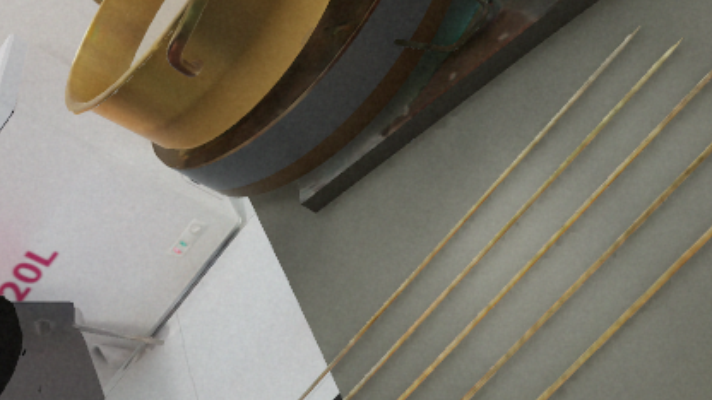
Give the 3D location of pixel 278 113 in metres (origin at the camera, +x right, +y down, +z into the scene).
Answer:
(-0.061, -0.067, 0.415)

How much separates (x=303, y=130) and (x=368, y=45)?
3.30 inches

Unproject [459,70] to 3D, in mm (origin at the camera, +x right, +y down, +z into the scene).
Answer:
(77, -95, 389)

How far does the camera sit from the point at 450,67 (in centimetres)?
39.7

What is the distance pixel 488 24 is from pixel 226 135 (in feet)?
0.766

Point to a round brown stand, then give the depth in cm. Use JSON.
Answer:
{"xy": [355, 24], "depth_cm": 39.6}

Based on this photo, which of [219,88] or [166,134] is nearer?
[219,88]

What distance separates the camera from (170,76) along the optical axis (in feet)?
1.326

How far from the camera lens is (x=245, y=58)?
0.411 m

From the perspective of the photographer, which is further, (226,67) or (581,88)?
(226,67)

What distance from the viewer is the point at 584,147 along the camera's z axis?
1.027ft

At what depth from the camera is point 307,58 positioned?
423 mm

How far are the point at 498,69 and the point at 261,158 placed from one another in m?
0.204

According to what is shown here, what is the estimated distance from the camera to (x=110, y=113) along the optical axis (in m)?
0.451

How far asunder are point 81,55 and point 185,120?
0.202 m

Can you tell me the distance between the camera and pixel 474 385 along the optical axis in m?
0.290

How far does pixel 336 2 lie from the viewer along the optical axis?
1.420 ft

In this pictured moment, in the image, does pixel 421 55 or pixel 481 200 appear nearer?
pixel 481 200
